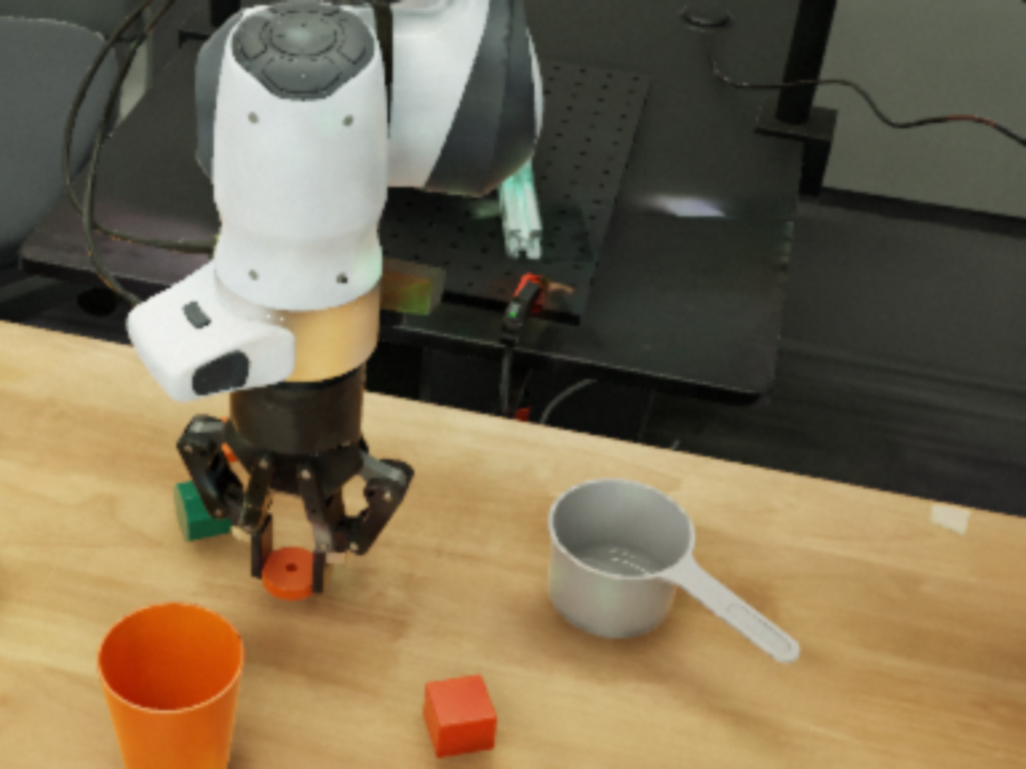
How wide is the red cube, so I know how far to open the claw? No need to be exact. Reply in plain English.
I'd say 4 centimetres.
